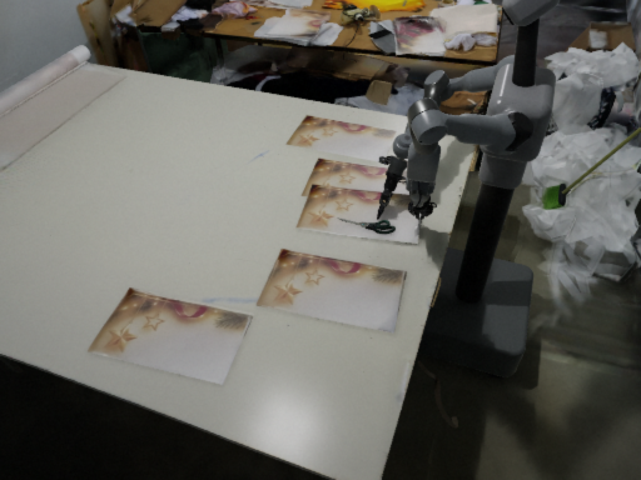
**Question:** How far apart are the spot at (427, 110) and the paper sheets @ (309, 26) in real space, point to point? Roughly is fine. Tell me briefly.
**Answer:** Estimated: 2.3 m.

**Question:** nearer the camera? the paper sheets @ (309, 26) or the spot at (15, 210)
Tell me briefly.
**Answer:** The spot at (15, 210), by the look of it.

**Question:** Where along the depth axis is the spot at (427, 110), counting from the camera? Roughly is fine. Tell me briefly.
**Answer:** It's about 1.4 m away.

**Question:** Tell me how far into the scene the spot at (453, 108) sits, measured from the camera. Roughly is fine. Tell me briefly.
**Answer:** I'd say 3.5 m.

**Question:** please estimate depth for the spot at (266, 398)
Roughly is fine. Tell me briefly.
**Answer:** Roughly 1.6 m.

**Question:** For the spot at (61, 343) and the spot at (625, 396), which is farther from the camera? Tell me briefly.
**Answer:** Farther: the spot at (625, 396)

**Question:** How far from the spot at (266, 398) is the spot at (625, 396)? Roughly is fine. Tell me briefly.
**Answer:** Around 1.8 m.

